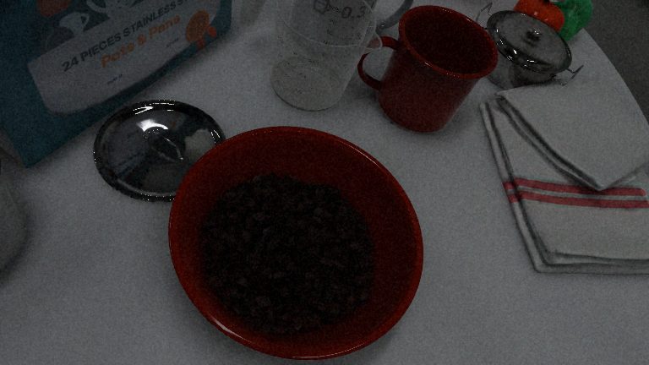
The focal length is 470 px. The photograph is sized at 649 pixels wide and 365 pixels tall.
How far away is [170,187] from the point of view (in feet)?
1.159

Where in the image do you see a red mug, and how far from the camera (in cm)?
[431, 60], 46.7 cm

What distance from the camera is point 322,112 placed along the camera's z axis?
432mm

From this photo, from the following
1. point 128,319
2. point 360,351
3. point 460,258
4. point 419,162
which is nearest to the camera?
point 128,319

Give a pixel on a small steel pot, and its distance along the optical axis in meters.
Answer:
[512,74], 0.495 meters

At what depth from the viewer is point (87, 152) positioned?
1.161 feet

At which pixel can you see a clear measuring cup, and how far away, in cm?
[334, 35], 43.4 cm

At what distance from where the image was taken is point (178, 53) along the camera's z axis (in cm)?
41.3

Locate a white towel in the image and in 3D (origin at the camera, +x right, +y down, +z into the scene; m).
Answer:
(572,179), at (0.236, -0.003, 0.445)

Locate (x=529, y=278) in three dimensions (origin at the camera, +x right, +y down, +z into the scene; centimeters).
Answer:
(16.8, 7.9, 38.4)

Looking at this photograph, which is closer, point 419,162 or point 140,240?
point 140,240

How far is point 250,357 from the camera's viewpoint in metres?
0.300

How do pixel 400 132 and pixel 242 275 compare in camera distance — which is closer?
pixel 242 275

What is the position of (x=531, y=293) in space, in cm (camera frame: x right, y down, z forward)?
(16.7, 8.9, 37.6)

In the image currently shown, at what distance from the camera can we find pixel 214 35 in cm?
44.4

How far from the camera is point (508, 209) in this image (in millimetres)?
419

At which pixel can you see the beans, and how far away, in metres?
(282, 262), 0.304 metres

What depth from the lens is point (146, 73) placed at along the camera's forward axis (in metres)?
0.389

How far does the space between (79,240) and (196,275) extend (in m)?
0.092

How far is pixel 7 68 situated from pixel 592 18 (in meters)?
1.422

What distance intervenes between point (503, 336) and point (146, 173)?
294 mm

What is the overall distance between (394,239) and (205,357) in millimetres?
147
